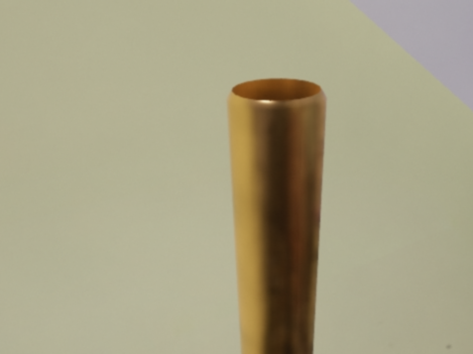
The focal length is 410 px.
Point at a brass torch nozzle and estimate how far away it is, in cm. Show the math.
Location: (266, 225)
Endpoints: (233, 217), (320, 217)
Size in the image = 320 - 233 = 87 px
Actual size ≈ 1.2 cm
Distance = focal length · actual size / size in the image = 410 · 1.2 / 87 = 5.7 cm
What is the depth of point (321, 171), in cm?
5.3
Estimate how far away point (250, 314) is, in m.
0.061
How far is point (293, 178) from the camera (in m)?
0.050
